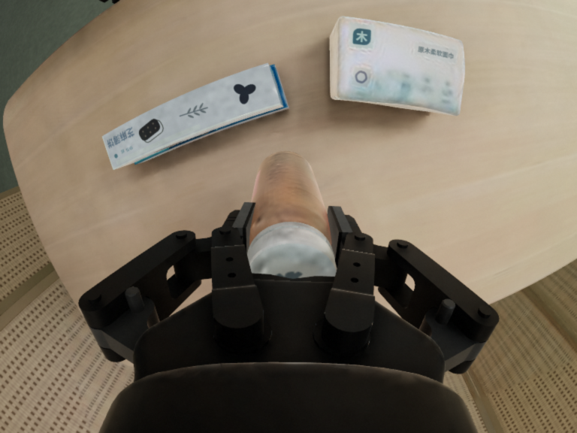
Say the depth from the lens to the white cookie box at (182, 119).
Roughly 0.251 m
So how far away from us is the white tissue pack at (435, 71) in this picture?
Roughly 0.232 m
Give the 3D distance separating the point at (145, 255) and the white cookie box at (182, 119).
Roughly 0.202 m
